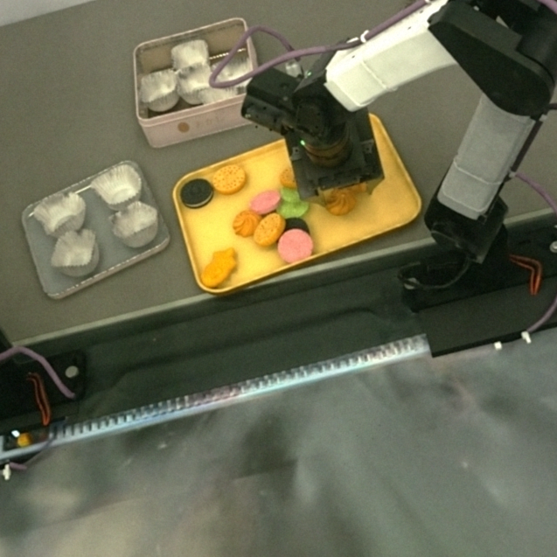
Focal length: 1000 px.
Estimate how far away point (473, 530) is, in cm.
101.6
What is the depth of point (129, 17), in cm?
170.7
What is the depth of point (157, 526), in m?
1.10
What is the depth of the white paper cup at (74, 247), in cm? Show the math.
Actual size ≈ 6.6 cm
Edges: (74, 229), (74, 276)
Size in pixels = 276 − 229 = 47 px
Depth = focal length × actual size / size in pixels = 1000 × 6.6 / 47 = 140.4 cm
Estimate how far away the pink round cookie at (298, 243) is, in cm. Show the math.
Actual size ≈ 4.4 cm
Edges: (279, 251), (311, 239)
Size in pixels = √((311 − 279)² + (251 − 239)²) = 34 px
Depth = focal length × actual size / size in pixels = 1000 × 4.4 / 34 = 129.4 cm
